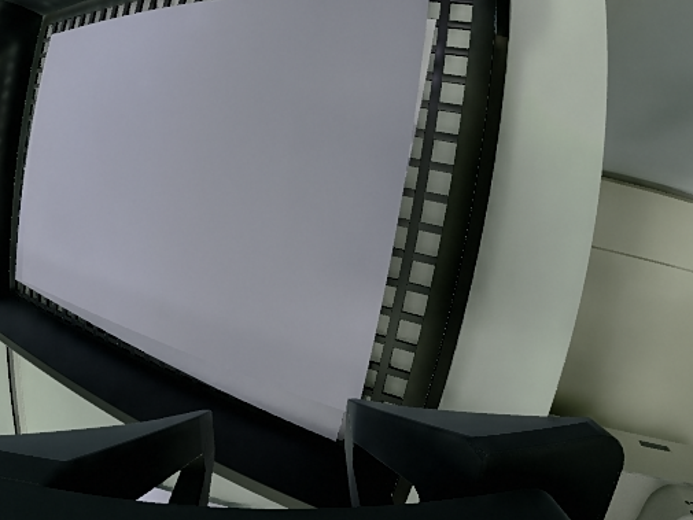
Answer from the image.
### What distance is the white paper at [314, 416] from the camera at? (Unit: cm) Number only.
22.1

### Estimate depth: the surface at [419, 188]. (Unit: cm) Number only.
19.8

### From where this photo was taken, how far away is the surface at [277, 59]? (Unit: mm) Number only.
212

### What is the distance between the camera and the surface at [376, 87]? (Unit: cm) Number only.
19.7

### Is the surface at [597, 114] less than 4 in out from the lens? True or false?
false

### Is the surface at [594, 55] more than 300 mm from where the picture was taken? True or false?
false

